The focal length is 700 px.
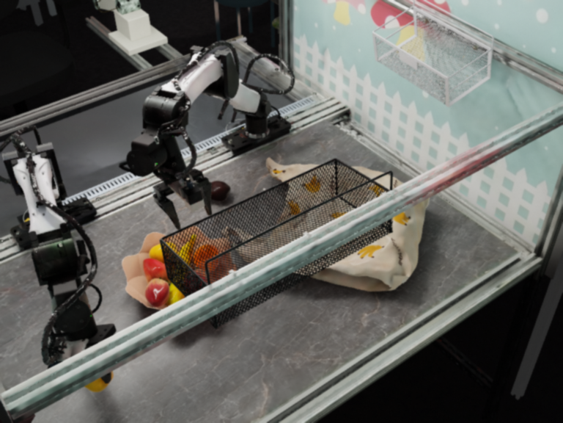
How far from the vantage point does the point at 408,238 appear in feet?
5.191

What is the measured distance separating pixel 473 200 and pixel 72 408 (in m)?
1.103

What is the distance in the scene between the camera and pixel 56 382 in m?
0.865

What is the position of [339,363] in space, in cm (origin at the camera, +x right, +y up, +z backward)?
(11.8, -30.5, -140.7)

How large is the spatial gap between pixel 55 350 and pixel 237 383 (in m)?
0.374

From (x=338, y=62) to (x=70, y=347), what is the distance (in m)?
1.211

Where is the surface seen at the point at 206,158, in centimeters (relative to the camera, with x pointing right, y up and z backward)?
(-20.8, 14.5, -192.7)

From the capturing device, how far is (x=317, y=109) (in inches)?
82.80

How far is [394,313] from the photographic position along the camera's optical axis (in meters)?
1.501

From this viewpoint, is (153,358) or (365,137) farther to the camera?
(365,137)

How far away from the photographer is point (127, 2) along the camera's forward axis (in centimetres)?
234.5

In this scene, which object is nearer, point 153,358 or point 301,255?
point 301,255

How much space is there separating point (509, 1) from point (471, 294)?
0.641 metres

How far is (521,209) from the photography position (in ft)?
5.563

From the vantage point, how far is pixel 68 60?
9.496 ft

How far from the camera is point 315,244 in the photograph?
1.050m

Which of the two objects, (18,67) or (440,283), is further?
(18,67)
